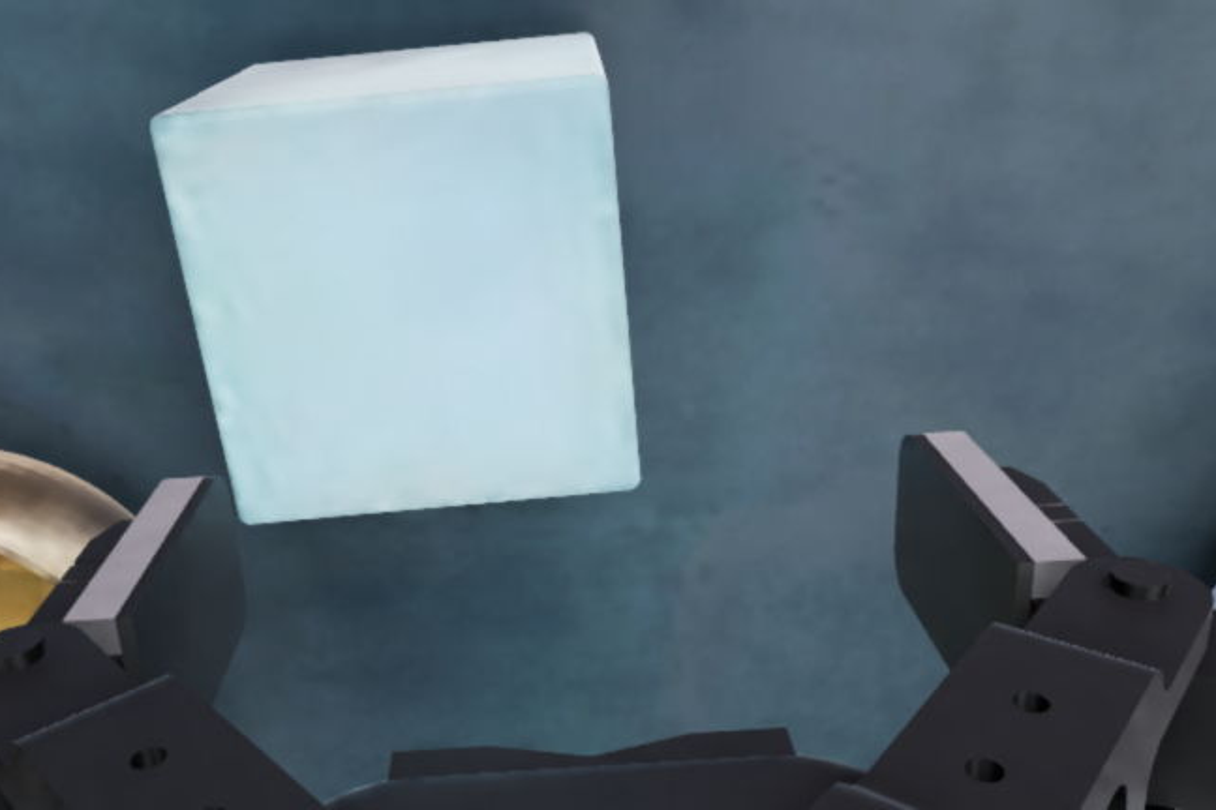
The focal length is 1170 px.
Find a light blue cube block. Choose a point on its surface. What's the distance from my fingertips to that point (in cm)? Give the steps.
Where the fingertips would meet: at (566, 503), depth ≈ 15.6 cm
Light blue cube block: at (415, 239), depth ≈ 18.6 cm
Forward = object depth - fingertip depth = 18.6 - 15.6 = 3.0 cm
Right of the fingertips ≈ -2.4 cm
Down from the fingertips ≈ -4.0 cm
Total distance = √(forward² + right² + down²) = √(3.0² + (-2.4)² + (-4.0)²) = 5.5 cm
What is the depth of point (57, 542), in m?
0.23
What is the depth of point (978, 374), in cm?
26.8
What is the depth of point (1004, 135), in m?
0.25
